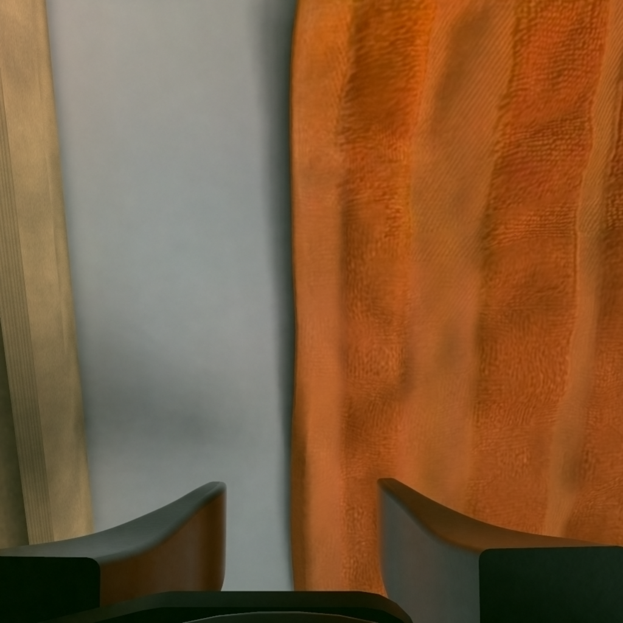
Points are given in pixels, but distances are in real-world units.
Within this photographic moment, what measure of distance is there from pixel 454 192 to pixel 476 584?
0.114 m

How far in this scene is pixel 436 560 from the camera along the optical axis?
6.8 centimetres

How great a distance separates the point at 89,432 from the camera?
158 millimetres

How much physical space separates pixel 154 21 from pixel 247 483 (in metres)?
0.160

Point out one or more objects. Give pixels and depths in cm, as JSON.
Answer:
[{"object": "wooden tray", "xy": [67, 307], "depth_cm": 14.5}]

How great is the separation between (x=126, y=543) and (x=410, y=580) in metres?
0.055

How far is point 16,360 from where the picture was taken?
0.126m

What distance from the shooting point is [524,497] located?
16.0 cm

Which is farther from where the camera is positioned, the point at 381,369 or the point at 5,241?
the point at 381,369

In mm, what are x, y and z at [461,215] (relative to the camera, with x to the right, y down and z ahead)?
(48, -31, 138)

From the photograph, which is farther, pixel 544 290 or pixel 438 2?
pixel 544 290

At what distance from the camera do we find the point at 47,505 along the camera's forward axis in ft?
0.447

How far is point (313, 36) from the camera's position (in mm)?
124

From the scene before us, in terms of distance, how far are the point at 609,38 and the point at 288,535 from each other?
7.84 inches

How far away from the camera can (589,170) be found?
136 mm

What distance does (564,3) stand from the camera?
0.121 m

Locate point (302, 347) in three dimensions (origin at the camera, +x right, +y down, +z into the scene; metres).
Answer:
(-0.003, 0.012, 0.147)
